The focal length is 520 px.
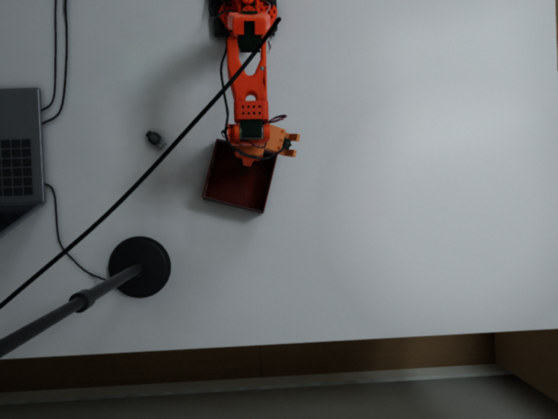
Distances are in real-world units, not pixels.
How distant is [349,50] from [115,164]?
508mm

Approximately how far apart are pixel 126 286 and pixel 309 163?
42.4 cm

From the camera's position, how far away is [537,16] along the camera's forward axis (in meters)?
1.04

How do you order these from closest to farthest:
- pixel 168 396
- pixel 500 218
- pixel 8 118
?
1. pixel 8 118
2. pixel 500 218
3. pixel 168 396

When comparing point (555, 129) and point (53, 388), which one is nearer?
point (555, 129)

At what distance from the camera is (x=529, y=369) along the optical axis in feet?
5.09

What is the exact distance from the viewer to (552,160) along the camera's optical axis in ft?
3.45

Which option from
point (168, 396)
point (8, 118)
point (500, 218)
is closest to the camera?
point (8, 118)

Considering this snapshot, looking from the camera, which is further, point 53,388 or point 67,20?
point 53,388

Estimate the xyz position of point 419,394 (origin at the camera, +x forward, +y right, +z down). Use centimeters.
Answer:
(158.9, 43.0, 56.6)

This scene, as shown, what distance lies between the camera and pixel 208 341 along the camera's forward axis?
101.7 centimetres

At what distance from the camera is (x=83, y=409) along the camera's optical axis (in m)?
1.57

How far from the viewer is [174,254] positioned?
1.01 meters

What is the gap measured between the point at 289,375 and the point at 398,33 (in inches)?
47.07

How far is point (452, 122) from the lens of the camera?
40.88 inches

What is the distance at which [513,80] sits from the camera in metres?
1.04

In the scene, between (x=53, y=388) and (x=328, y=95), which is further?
(x=53, y=388)

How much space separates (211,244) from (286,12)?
478 mm

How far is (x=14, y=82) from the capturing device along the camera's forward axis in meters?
0.99

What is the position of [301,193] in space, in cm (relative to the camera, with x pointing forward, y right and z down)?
(102.3, 4.5, -3.2)

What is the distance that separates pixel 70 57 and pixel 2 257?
0.40 meters

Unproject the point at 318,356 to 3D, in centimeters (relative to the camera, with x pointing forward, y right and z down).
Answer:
(177.6, 13.5, 50.1)

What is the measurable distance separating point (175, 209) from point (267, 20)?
15.64 inches
